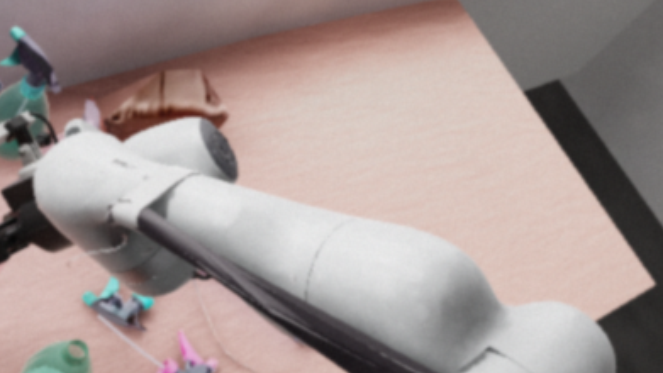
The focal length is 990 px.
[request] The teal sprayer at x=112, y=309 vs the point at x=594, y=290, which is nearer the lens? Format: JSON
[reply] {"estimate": "teal sprayer at x=112, y=309"}
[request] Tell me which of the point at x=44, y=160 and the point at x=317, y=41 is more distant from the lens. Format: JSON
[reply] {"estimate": "point at x=317, y=41"}
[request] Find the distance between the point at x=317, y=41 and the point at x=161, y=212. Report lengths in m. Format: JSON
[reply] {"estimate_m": 1.10}
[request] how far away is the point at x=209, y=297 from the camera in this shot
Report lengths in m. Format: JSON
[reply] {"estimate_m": 1.43}
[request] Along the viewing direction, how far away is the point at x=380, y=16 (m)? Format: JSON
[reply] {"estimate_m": 1.99}
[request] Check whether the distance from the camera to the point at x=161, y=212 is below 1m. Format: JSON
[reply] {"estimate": true}
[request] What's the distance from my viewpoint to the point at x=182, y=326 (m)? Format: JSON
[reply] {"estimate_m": 1.38}
